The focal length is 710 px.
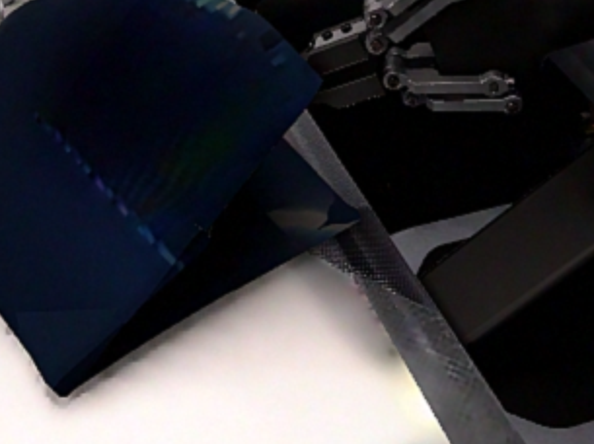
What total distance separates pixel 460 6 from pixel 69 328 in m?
0.232

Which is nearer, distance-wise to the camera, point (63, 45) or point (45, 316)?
point (45, 316)

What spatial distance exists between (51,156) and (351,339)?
186 mm

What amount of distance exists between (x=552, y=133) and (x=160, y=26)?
919 millimetres

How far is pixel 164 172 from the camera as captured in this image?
345 millimetres

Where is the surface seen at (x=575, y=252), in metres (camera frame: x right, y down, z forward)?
(0.309, 0.033, 0.809)

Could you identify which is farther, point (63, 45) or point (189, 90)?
point (63, 45)

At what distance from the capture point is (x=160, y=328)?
0.351 metres

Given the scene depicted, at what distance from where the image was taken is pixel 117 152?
1.167ft

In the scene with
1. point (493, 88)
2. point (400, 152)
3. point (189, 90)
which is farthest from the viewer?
point (400, 152)

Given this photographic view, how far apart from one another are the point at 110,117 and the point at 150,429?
157 millimetres

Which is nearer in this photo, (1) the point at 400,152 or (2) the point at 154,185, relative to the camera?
(2) the point at 154,185

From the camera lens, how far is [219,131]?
1.117ft

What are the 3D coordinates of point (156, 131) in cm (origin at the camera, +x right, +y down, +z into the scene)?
(-7.1, -4.6, 35.1)

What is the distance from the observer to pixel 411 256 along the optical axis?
103.8 centimetres

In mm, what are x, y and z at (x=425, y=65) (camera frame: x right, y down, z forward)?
(63, -77, 348)

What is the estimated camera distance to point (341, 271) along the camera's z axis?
15.40 inches

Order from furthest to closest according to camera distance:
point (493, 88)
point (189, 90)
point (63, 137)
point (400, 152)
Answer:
1. point (400, 152)
2. point (63, 137)
3. point (189, 90)
4. point (493, 88)

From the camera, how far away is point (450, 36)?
316 millimetres

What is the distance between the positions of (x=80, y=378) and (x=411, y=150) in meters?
0.817

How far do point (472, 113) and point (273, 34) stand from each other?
80.9 cm

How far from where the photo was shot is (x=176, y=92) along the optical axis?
13.90 inches

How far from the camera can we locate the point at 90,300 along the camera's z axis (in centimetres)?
33.7
